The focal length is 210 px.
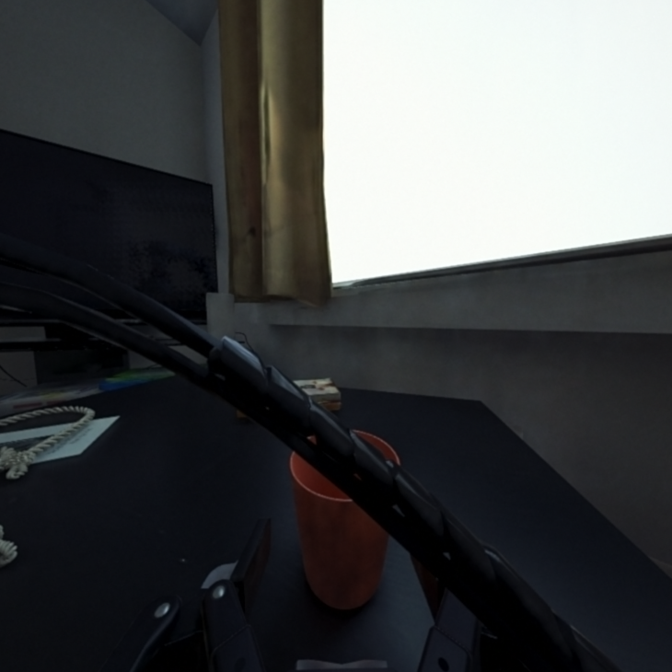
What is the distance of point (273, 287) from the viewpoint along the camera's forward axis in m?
0.689

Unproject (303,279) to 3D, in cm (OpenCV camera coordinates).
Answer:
(-12.0, -20.0, 77.9)

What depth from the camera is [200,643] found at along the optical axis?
74mm

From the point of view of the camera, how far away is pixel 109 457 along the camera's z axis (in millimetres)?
275

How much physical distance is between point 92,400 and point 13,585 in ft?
1.519

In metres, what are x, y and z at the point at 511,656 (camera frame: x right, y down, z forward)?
(0.061, 0.112, 0.070)

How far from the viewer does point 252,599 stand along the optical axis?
0.096 m

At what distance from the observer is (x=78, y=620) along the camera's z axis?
0.401 feet

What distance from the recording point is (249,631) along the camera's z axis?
0.066m

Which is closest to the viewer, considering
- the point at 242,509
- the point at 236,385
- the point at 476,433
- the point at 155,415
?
the point at 236,385

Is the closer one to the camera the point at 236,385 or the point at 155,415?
the point at 236,385

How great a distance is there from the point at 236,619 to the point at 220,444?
0.276 m

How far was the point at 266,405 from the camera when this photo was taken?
45 mm

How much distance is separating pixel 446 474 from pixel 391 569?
0.439 ft

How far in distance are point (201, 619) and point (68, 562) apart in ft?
0.582

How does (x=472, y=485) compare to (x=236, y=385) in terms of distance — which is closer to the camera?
(x=236, y=385)

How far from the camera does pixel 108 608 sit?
0.128 m
